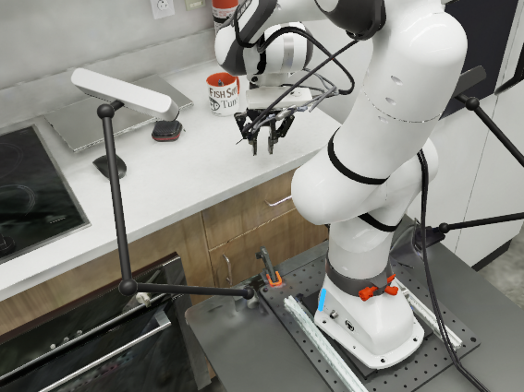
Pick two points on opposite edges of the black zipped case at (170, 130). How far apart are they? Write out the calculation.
Physical size: about 7.6 cm
Edges: (152, 130), (181, 130)
Size in pixels = 181 - 152 = 29 px
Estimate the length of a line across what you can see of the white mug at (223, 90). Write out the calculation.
Physical size: about 12.7 cm
Edges: (221, 72), (227, 116)
Size in pixels = sqrt((227 - 221)^2 + (116 - 72)^2) = 44 px
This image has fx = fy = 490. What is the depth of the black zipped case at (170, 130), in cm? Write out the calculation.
Distance from the camera = focal length * physical size / size in pixels = 490 * 7.6 / 29 = 128.4 cm
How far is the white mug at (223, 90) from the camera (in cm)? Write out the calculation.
Distance from the camera = focal length * physical size / size in pixels = 490 * 12.7 / 44 = 141.4 cm
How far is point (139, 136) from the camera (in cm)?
133.1
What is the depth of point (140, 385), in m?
1.36
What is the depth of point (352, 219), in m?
0.85
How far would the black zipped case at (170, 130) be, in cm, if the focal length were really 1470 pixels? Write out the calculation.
Distance from the camera = focal length * physical size / size in pixels = 1470 * 7.6 / 29 = 385.2 cm
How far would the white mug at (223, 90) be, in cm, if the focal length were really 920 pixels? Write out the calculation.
Distance from the camera = focal length * physical size / size in pixels = 920 * 12.7 / 44 = 265.5 cm
